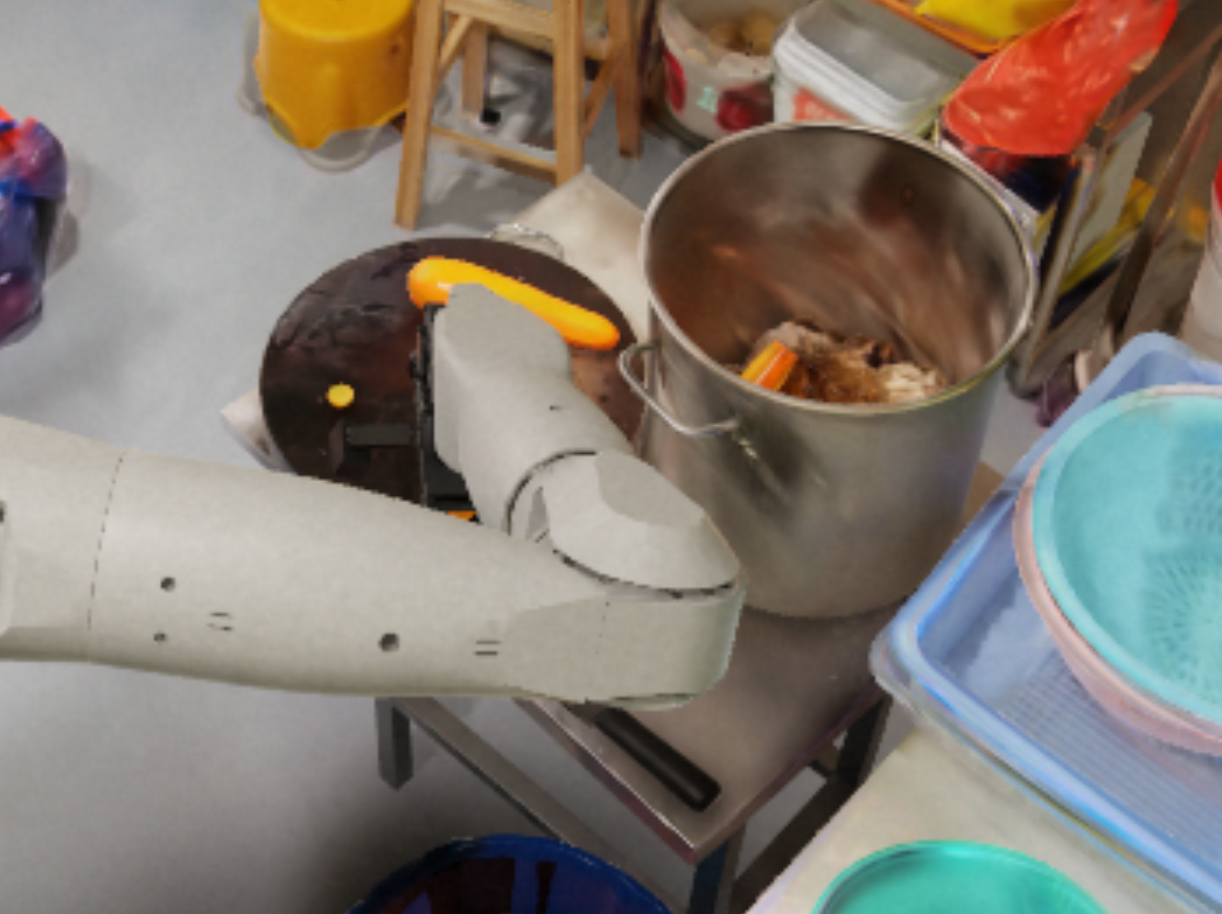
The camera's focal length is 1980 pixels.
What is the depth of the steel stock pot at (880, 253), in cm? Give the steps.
True size ≈ 28.8 cm
Opposite edges: (648, 305), (987, 427)
Size in pixels = sqrt((987 - 648)^2 + (427 - 305)^2) = 360 px
Depth = focal length * true size / size in pixels = 1980 * 28.8 / 360 = 158.4 cm
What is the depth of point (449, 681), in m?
1.021
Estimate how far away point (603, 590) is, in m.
1.041
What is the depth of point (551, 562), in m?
1.034
